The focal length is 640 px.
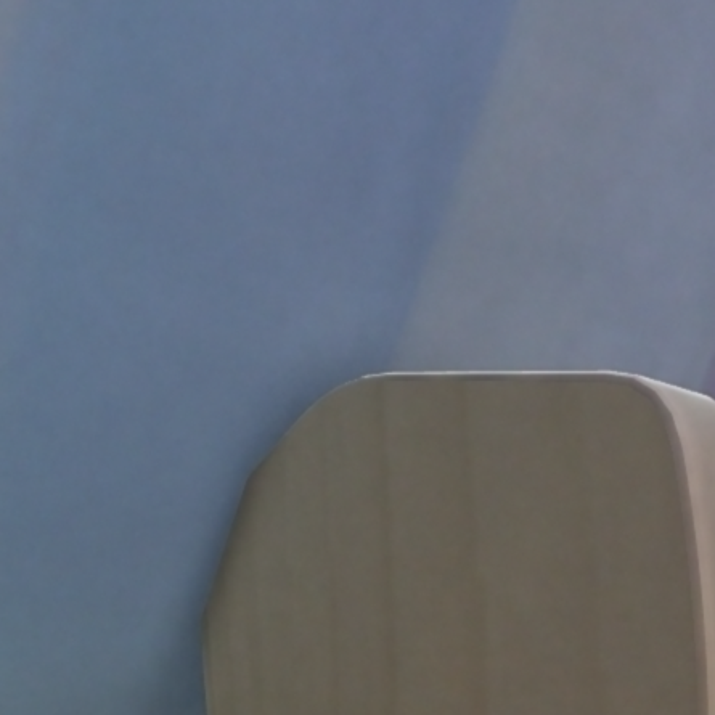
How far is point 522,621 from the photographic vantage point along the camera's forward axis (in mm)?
43

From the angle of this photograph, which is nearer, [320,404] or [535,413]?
[535,413]

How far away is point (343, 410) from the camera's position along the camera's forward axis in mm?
64

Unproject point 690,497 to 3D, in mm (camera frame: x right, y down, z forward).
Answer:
(21, 8, 35)

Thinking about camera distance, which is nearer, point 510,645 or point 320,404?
point 510,645

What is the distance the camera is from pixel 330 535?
6.3cm

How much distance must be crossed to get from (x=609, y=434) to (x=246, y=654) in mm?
55

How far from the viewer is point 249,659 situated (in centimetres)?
7.2

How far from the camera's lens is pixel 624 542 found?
3.8 centimetres

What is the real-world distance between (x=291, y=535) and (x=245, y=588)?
1.3 cm

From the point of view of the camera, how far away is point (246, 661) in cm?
7.2

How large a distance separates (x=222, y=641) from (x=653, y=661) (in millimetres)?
60

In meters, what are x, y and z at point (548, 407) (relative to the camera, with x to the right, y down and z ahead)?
(0.014, 0.004, 0.045)

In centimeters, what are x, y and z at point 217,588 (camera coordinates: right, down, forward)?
(-1.9, 3.1, 8.1)

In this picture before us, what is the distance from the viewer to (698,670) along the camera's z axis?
0.032 meters

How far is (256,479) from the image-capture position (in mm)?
76

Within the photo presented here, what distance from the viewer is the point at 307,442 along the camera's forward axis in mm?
69

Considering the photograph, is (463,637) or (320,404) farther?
(320,404)

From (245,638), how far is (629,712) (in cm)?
5.2
